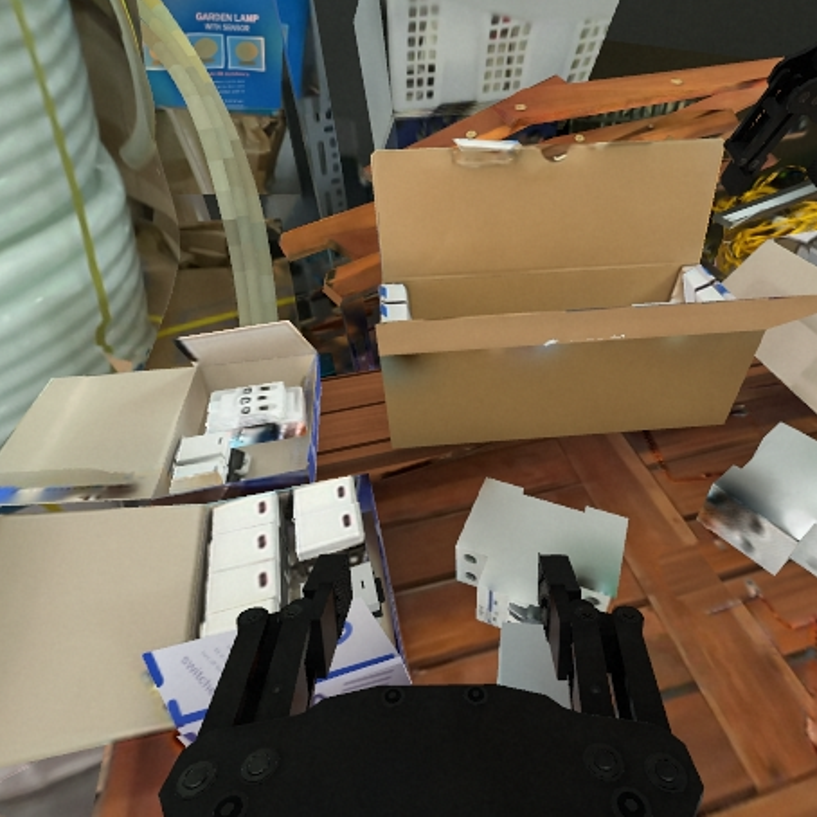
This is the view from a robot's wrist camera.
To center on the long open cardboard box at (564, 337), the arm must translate right.
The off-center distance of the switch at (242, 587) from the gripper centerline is 11.2 centimeters to the left.
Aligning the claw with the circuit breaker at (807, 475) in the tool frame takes 23.2 centimeters to the right and 5.1 centimeters down.
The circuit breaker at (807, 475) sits 29.2 centimeters from the gripper's fingertips.
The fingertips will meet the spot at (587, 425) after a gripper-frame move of 10.8 centimeters to the right, 4.6 centimeters down and 25.1 centimeters forward.
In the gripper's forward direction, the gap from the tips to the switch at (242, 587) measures 9.8 centimeters.
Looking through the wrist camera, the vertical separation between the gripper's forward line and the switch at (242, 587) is 8.2 centimeters down.
